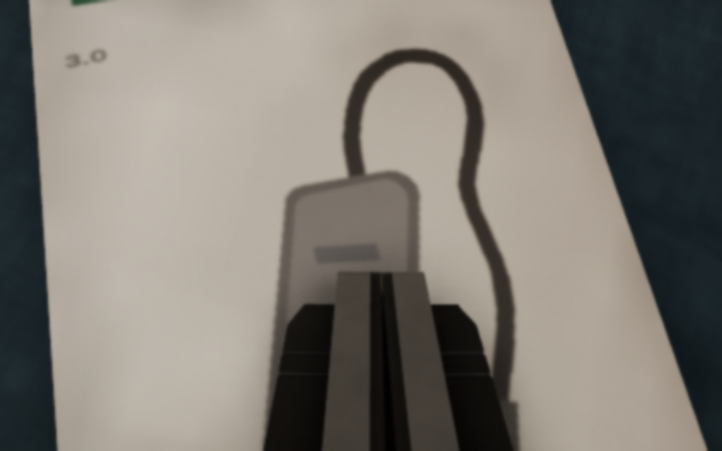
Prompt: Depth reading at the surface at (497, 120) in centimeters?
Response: roughly 11.6 cm

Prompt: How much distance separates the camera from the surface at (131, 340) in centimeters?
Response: roughly 10.5 cm

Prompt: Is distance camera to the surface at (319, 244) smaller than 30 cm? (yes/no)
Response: yes

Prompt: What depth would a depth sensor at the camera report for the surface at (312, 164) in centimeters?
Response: roughly 11.4 cm

